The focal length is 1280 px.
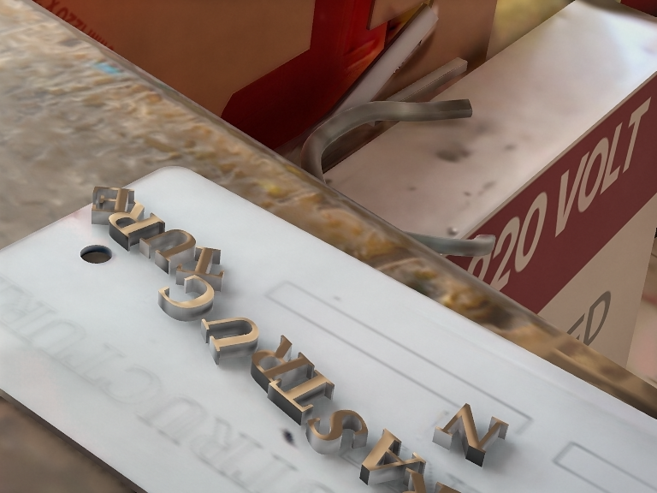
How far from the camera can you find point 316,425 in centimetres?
33.6

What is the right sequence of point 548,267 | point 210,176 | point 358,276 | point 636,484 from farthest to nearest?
1. point 548,267
2. point 210,176
3. point 358,276
4. point 636,484

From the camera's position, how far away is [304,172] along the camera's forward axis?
452mm

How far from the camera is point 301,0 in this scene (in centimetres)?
110.7

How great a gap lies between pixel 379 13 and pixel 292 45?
0.132m

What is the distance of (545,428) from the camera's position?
13.80 inches

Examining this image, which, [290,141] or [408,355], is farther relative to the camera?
[290,141]

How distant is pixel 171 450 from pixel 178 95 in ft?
0.638

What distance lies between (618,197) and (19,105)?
109.9cm

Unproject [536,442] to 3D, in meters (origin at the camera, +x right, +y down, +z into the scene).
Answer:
(0.056, 0.053, 0.346)

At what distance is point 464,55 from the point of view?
4.608 feet

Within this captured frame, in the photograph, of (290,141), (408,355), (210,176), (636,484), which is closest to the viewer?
(636,484)

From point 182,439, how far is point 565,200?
3.390ft

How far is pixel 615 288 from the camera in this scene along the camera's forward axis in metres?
1.595

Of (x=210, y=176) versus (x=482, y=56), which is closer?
(x=210, y=176)

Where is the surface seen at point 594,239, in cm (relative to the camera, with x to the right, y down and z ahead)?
(30.2, -0.8, 145.3)

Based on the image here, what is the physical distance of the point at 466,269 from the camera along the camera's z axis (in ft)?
3.779

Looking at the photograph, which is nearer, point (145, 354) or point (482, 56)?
point (145, 354)

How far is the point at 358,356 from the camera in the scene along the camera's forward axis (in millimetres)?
367

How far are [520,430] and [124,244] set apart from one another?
13.5 cm

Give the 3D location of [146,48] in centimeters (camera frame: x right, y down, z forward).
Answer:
(-13.7, -14.9, 96.9)

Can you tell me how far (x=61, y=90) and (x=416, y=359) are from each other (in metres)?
0.192

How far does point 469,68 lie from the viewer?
1429 mm
